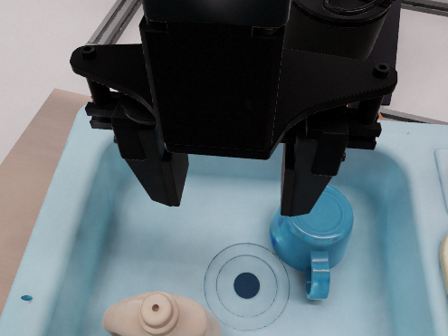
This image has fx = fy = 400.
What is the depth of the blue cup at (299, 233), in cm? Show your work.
Physical span ≈ 5.4 cm
Opposite edges: (270, 221), (345, 252)
Span in pixels = √((345 − 270)² + (252 − 221)²) = 81 px
Depth = focal length × physical span ÷ span in pixels = 400 × 5.4 ÷ 81 = 26.7 cm
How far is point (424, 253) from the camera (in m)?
0.23
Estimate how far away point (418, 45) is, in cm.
49.1
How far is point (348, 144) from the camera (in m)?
0.14
